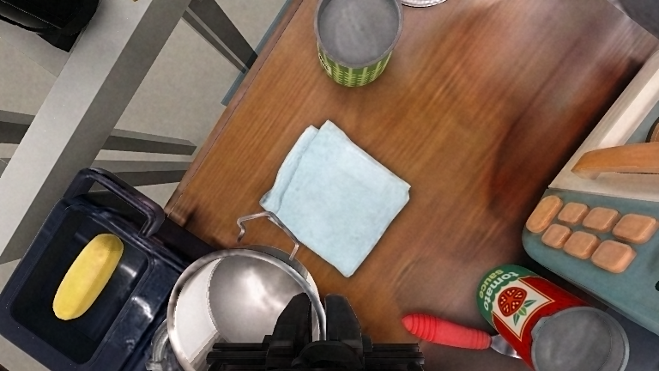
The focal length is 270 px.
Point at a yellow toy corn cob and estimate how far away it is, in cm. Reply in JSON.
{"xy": [95, 266], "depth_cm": 23.2}
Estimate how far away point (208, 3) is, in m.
0.45
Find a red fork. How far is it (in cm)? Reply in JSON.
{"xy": [431, 332], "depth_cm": 24.7}
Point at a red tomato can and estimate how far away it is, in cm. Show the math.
Position in the image: (516, 306)
Opposite edges: (499, 333), (549, 281)
Apparent size = sqrt((549 - 499)**2 + (333 - 281)**2) = 72 px
True size ~ 5.8 cm
Depth = focal length * true size / apparent size = 270 * 5.8 / 72 = 21.8 cm
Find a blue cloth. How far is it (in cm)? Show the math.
Position in the image: (341, 209)
Opposite edges: (285, 158), (382, 233)
Apparent size = sqrt((382 - 285)**2 + (233 - 158)**2) = 123 px
True size ~ 11.4 cm
Depth = focal length * true size / apparent size = 270 * 11.4 / 123 = 25.0 cm
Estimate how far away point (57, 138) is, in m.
0.27
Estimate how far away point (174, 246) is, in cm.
23.3
